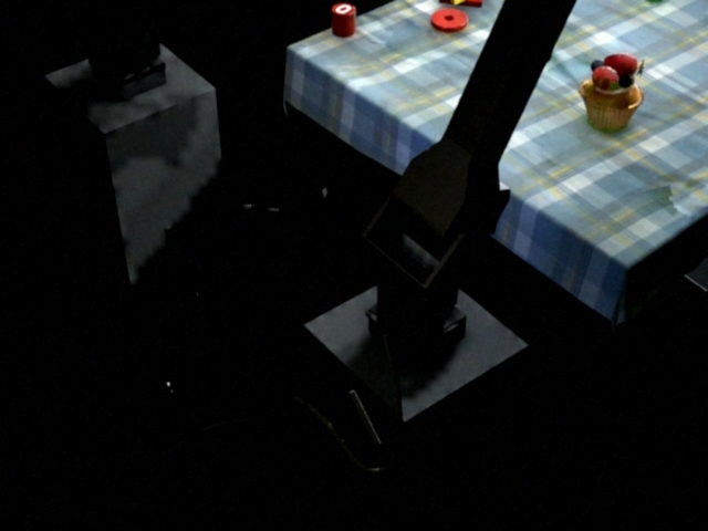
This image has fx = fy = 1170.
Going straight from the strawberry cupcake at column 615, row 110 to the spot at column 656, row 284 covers 19 cm.
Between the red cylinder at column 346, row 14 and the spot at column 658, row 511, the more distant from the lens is the spot at column 658, row 511.
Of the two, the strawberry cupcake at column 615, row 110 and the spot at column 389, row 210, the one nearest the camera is the spot at column 389, row 210.
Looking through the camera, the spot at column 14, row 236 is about 226 cm away.
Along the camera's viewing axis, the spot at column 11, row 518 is 178 cm out.
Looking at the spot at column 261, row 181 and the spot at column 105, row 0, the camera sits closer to the spot at column 105, row 0.
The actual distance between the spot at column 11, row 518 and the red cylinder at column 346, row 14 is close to 94 cm.
